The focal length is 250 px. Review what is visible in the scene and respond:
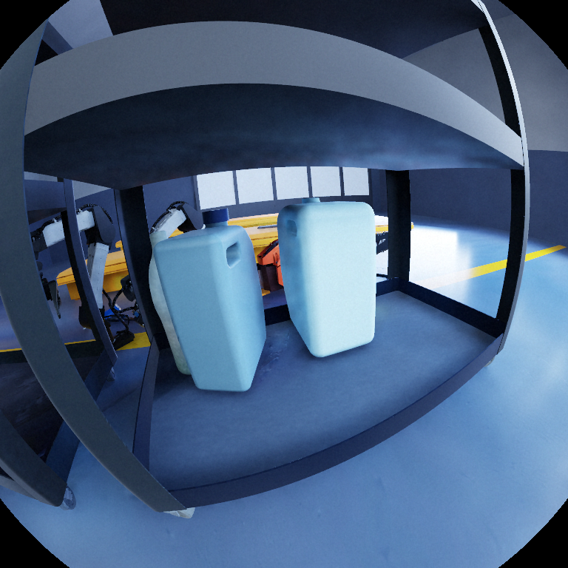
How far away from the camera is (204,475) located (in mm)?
237

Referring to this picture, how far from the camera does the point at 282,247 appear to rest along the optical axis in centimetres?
50.7

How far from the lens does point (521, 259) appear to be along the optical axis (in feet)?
1.002

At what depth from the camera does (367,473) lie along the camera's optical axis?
27.2cm

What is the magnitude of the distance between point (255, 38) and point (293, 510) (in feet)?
1.570

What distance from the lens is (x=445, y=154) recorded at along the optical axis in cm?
30.9

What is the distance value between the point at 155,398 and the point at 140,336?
16.80 inches

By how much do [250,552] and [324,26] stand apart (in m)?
0.938

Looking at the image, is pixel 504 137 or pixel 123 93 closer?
pixel 123 93

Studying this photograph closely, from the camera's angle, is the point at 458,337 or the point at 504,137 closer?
the point at 504,137

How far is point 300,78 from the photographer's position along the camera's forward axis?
4.54 inches

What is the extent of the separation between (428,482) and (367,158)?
0.571 m

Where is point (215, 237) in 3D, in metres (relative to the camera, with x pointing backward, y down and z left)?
(-0.296, -0.059, 0.086)

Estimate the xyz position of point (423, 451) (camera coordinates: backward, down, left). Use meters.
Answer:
(-0.283, 0.268, -0.223)

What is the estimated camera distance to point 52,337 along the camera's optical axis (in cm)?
10.5

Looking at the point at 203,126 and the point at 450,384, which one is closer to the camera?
the point at 203,126

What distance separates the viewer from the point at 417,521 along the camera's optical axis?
0.177m
